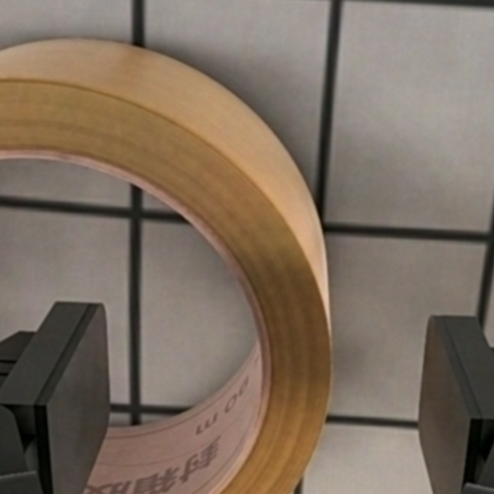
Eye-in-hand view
Estimate how far the spot at pixel (361, 30) sits to the left or right of the gripper tips. Reply in plain English.
Answer:
Approximately 0.7in right.
How far is the spot at pixel (296, 404) from the end effector fingertips? Reply in plain English.
Answer:
I'd put it at 1.0in.
In the gripper's frame of reference, is the spot at pixel (361, 30) up or down from the jaws' axis, and how much? Reply in plain English.
Answer:
Move 1.7in up.
Approach-axis distance from fingertips to the spot at pixel (361, 30), please. Reply in plain English.
Answer:
2.6in ahead.
